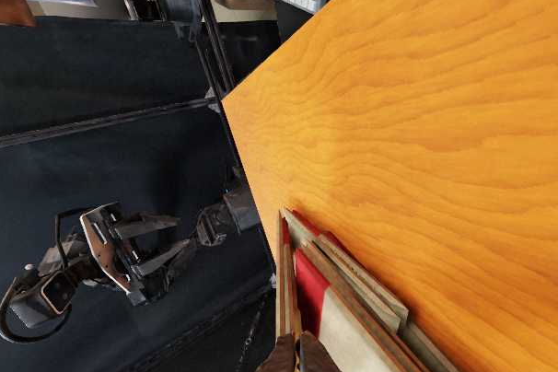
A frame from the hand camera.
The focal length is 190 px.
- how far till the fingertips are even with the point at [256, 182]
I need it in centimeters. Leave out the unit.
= 15.3
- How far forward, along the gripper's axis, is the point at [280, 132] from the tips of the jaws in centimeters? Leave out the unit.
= 5.5
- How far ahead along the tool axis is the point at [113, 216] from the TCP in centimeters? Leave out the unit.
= 24.5
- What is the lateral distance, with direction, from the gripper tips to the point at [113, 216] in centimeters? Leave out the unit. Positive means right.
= -30.6
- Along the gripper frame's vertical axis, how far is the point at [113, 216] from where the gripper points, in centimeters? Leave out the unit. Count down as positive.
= 2.5
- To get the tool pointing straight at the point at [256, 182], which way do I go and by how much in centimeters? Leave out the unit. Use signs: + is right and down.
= -4.5, -4.6
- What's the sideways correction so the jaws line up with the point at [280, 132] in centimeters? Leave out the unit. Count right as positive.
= -0.9
